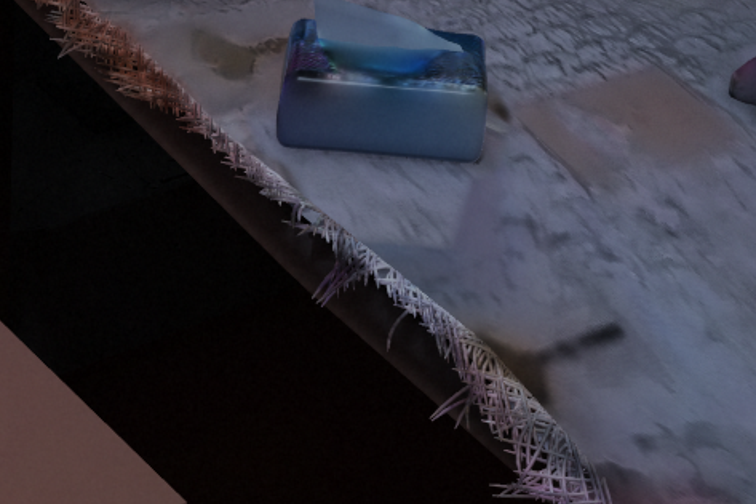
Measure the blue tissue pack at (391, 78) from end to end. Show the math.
Real span ≈ 13.5 cm
Edges: (281, 69), (487, 86)
Span in pixels = √((487 − 281)² + (86 − 69)²) = 207 px
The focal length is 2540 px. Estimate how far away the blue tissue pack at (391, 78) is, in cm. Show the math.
Depth = focal length × real span ÷ span in pixels = 2540 × 13.5 ÷ 207 = 165.7 cm
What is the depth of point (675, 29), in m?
1.861
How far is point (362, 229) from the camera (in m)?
1.612
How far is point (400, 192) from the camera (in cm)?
165.1
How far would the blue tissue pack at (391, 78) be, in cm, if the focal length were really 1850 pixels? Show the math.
Depth = focal length × real span ÷ span in pixels = 1850 × 13.5 ÷ 207 = 120.7 cm
